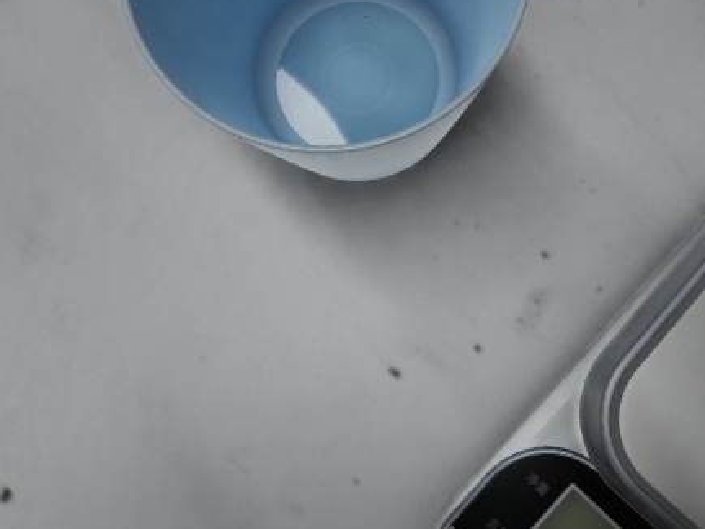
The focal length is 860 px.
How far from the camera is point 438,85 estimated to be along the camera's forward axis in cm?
22.9

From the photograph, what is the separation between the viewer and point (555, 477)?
0.199 meters

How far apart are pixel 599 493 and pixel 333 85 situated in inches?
4.85

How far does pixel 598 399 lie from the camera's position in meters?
0.188

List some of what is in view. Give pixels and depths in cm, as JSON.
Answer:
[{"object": "light blue cup", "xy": [307, 8], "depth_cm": 23.3}]

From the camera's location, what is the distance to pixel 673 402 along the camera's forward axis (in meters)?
0.184

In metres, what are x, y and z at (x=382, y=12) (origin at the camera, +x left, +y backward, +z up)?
(-0.008, -0.232, 0.069)

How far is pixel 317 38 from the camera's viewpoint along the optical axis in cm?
23.2

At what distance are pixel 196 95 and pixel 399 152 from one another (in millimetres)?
41

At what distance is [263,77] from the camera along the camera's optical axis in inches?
9.12

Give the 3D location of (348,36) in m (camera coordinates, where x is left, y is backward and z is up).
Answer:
(0.001, -0.232, 0.062)

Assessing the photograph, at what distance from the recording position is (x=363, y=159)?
0.166 metres

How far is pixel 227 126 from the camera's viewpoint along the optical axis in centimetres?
15.2
